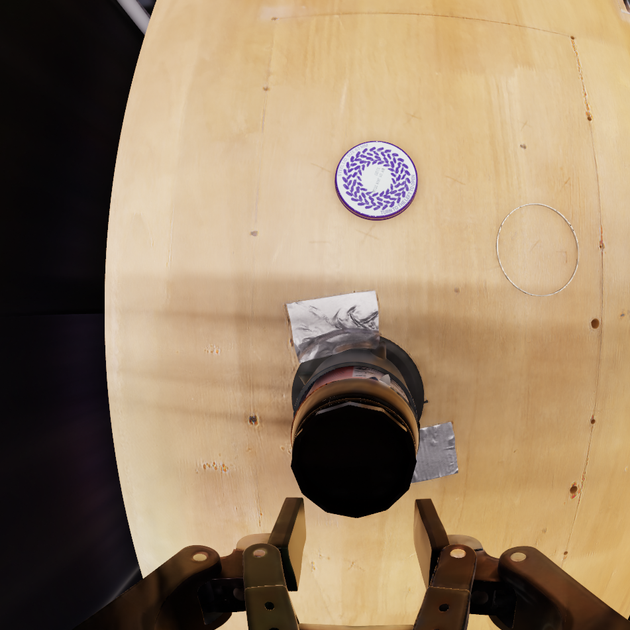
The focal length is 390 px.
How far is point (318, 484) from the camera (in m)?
0.183
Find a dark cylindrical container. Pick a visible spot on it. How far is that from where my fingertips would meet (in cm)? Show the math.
Where the fingertips would meet: at (359, 516), depth ≈ 15.1 cm
Dark cylindrical container: at (347, 464), depth ≈ 18.3 cm
Forward = object depth - fingertip depth = 18.3 - 15.1 = 3.2 cm
Right of the fingertips ≈ -0.6 cm
Down from the fingertips ≈ -1.2 cm
Total distance = √(forward² + right² + down²) = √(3.2² + (-0.6)² + (-1.2)²) = 3.5 cm
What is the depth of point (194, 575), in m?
0.088
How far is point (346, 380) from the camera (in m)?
0.206
